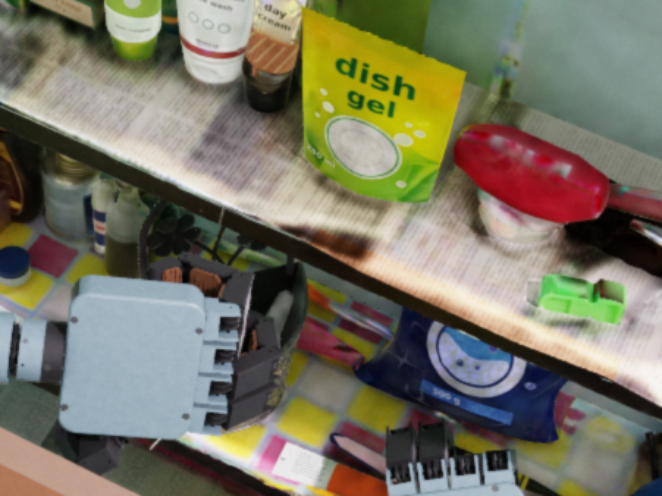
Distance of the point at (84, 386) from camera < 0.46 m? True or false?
false
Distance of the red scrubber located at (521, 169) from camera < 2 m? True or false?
true
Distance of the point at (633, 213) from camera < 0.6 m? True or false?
false
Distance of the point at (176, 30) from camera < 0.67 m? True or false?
false
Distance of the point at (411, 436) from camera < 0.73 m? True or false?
false
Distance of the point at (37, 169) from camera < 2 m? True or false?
true
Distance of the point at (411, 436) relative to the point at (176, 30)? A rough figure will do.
approx. 0.37 m
